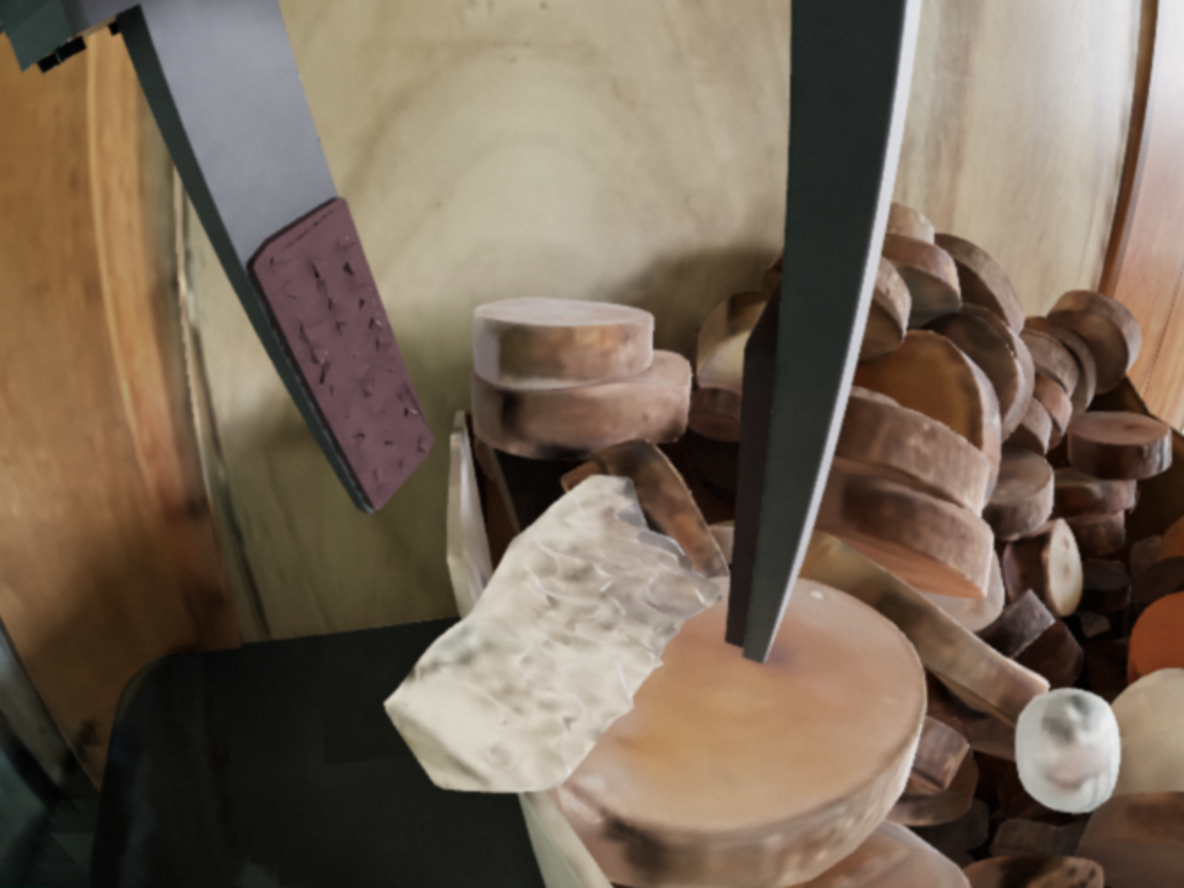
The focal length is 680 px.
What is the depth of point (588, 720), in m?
0.11
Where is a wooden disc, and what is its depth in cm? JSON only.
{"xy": [606, 338], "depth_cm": 19.9}
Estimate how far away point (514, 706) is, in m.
0.11
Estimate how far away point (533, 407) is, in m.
0.20
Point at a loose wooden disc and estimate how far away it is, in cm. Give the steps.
Position in the image: (548, 438)
Endpoints: (473, 421), (689, 397)
Span in pixels = √((689 - 473)² + (421 - 397)²) = 217 px
True span ≈ 7.1 cm
Distance from the camera = focal length · true span / span in pixels = 680 · 7.1 / 217 = 22.2 cm
